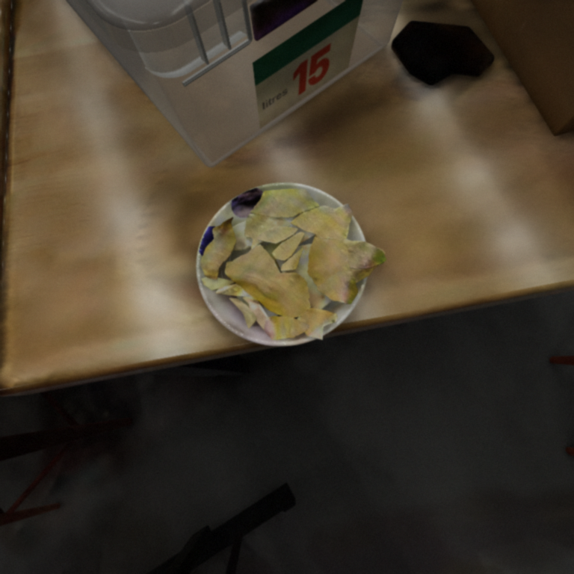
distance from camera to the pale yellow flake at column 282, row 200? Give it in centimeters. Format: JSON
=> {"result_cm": 28.4}
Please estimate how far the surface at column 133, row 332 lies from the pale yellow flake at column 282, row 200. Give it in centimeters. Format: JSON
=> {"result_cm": 16.9}
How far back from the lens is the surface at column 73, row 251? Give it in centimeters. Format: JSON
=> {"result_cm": 31.5}
